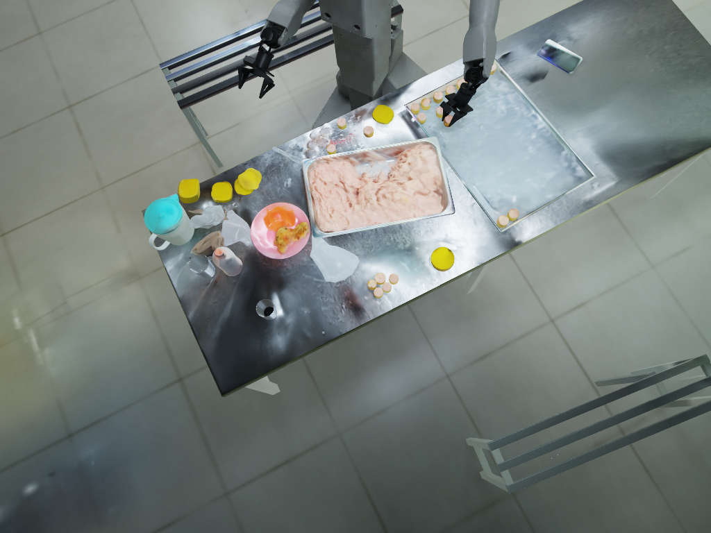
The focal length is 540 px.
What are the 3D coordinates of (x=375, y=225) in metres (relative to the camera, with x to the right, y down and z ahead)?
(0.072, -0.151, 1.983)

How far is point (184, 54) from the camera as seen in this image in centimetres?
255.6

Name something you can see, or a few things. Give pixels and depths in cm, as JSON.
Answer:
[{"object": "translucent plastic bag", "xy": [237, 226], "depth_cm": 201.3}, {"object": "jug turquoise lid", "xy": [160, 214], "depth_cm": 190.5}, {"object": "fried fritter", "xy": [289, 234], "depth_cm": 202.9}, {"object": "slatted bench", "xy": [240, 48], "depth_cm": 256.2}, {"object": "translucent bottle", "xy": [230, 269], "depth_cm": 195.4}]

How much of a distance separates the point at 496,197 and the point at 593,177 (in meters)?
0.365

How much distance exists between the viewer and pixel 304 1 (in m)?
2.071

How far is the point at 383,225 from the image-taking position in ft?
6.500

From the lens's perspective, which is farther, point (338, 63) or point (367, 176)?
point (338, 63)

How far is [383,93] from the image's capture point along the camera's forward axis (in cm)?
269.9

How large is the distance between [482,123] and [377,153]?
0.443 metres

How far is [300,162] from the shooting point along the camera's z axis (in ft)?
7.042

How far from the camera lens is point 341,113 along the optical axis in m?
2.842

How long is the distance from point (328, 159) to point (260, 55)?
0.458 metres

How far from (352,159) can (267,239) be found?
44.6cm

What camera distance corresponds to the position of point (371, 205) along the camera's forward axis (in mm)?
2032

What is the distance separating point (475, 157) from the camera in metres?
2.113

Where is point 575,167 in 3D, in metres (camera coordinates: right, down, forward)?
(0.842, -0.378, 2.078)

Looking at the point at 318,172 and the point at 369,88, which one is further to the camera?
the point at 369,88

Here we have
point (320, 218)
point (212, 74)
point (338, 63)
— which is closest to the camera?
point (320, 218)
